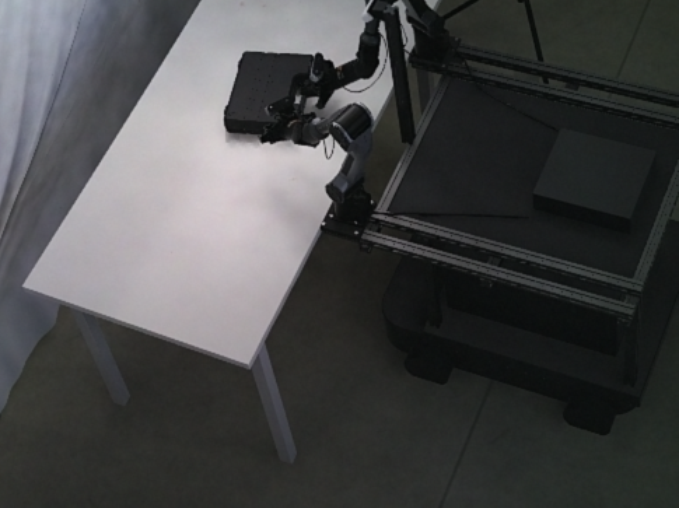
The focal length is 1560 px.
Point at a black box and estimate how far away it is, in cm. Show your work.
Pixel: (599, 181)
Edges: (544, 166), (645, 193)
Span in pixels = √((645 - 544)² + (193 - 166)²) = 105 px
Real span ≈ 26.6 cm
Depth = focal length · real span / span in pixels = 1560 · 26.6 / 105 = 395.2 cm
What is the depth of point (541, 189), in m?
4.039
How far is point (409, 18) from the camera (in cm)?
432.3
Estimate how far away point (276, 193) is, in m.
4.233
